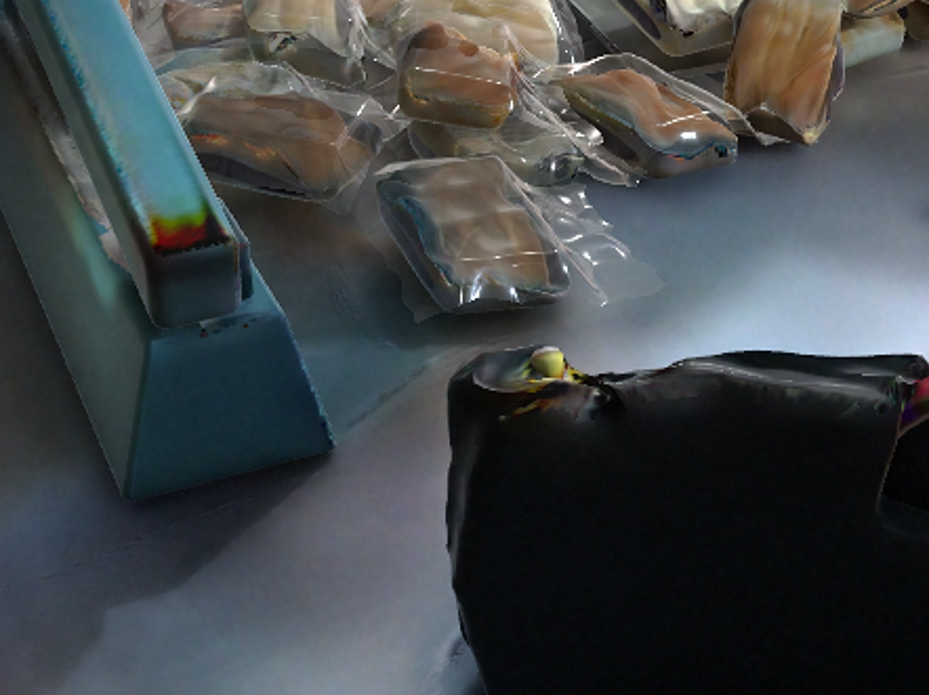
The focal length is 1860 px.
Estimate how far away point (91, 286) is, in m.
0.870
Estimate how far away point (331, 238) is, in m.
1.015
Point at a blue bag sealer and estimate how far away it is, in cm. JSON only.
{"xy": [211, 391], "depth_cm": 80.9}
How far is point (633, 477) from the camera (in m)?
0.631
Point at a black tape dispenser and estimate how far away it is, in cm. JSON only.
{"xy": [827, 483], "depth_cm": 63.1}
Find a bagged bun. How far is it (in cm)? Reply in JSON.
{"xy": [286, 129], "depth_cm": 101.4}
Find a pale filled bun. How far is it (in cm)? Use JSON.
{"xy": [665, 1], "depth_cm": 113.0}
